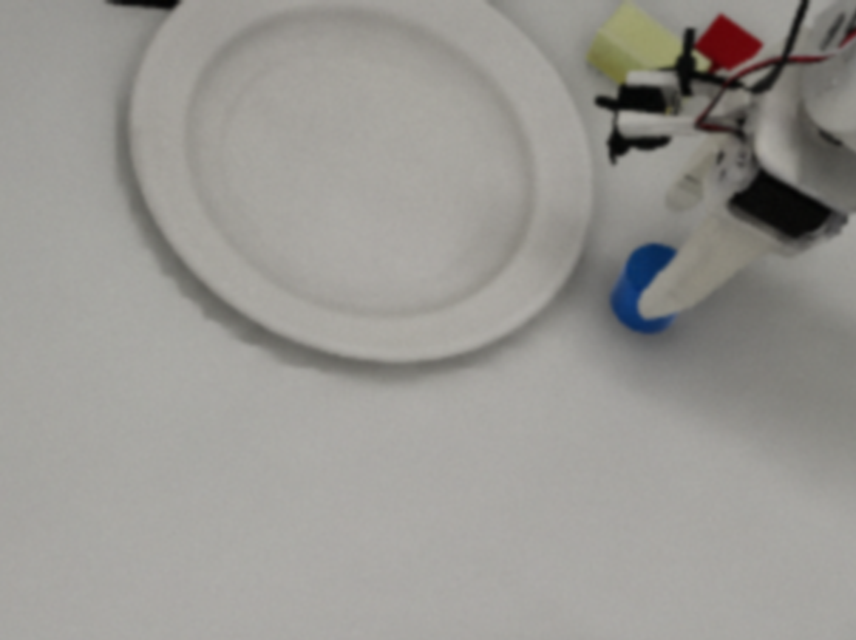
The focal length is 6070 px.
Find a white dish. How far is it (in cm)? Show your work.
Location: (276, 154)
Endpoints: (138, 181), (595, 181)
Span in pixels = 595 − 138 = 457 px
True span ≈ 17.0 cm
Depth = focal length × true span / span in pixels = 6070 × 17.0 / 457 = 225.8 cm
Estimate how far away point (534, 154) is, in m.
2.215
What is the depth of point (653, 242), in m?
2.222
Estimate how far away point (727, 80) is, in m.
2.082
